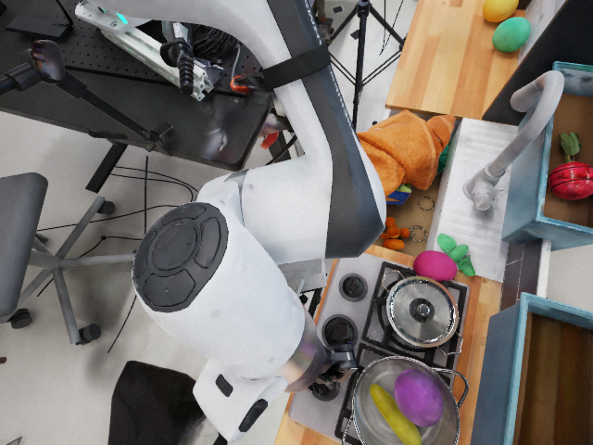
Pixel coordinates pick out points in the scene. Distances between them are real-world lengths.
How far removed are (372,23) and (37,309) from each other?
2127 millimetres

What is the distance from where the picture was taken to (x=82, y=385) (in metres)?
1.094

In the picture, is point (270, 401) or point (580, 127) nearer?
point (270, 401)

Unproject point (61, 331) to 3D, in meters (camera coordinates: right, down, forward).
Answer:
(-0.973, 0.451, 1.185)

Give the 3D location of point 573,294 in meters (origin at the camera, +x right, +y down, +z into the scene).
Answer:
(0.926, 0.240, 0.957)

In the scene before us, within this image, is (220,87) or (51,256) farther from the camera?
(51,256)

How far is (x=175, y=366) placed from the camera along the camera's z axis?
3.501ft

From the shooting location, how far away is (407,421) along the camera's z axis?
0.382 meters

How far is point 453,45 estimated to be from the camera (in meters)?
0.674

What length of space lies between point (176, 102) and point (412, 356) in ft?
2.029

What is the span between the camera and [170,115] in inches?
21.72

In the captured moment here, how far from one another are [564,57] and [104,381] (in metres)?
1.569

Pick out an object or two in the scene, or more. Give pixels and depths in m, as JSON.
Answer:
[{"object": "green toy", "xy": [520, 31], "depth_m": 0.593}, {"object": "gray faucet lever", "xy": [485, 199], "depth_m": 0.469}, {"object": "purple toy", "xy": [422, 393], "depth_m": 0.364}, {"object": "chair", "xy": [21, 220], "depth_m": 0.875}, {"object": "gray faucet spout", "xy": [553, 80], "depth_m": 0.356}]

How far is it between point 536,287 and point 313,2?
2.154ft

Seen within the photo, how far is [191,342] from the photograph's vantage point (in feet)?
0.589

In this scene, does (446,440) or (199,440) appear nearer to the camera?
(446,440)

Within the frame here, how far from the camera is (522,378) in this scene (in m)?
0.310

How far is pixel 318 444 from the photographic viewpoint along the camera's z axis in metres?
0.443
